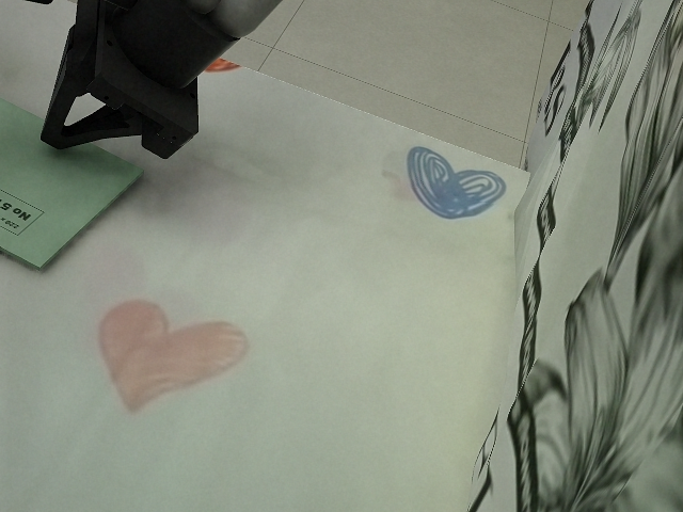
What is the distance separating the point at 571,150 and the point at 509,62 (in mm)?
1910

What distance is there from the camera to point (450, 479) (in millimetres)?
496

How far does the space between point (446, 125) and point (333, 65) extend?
0.291 meters

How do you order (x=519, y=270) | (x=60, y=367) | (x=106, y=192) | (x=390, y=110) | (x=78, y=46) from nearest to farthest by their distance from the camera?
(x=60, y=367) < (x=78, y=46) < (x=106, y=192) < (x=519, y=270) < (x=390, y=110)

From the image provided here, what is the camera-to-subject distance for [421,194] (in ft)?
2.186

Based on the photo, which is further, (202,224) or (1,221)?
(202,224)

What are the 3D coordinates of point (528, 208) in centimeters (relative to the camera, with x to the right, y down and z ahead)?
(12.5, -3.2, 62.8)

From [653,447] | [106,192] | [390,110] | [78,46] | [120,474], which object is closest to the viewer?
[653,447]

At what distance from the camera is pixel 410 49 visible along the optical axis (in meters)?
2.253

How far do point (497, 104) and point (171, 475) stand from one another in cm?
183.6

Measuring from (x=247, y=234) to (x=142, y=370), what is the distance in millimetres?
128

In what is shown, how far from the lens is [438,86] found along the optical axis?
2.167 meters

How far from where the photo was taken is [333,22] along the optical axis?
2249 millimetres

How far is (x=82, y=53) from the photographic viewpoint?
1.688ft

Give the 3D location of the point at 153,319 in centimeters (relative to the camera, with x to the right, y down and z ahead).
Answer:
(-10.5, 3.5, 52.6)

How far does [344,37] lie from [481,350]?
1.743 meters

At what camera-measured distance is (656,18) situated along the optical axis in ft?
1.315

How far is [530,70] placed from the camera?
7.634 feet

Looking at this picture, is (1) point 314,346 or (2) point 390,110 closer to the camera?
(1) point 314,346

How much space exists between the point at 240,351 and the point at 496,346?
159 millimetres

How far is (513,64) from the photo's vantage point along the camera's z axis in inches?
91.65

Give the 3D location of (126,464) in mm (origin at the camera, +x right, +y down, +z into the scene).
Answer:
(-105, 102, 458)

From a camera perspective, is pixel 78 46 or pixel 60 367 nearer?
pixel 60 367
